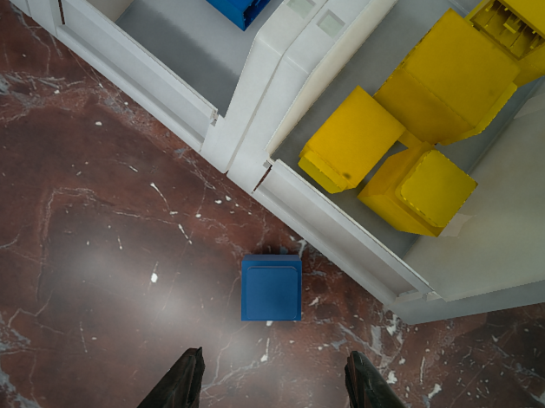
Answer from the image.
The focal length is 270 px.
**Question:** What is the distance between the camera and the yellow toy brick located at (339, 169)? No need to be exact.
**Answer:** 13 cm

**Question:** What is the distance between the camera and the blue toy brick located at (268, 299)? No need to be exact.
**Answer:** 14 cm

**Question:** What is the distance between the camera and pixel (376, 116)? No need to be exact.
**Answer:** 13 cm

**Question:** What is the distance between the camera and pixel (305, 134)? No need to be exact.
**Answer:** 16 cm

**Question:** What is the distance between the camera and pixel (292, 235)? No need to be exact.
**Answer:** 16 cm

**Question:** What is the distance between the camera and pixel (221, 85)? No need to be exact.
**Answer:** 16 cm

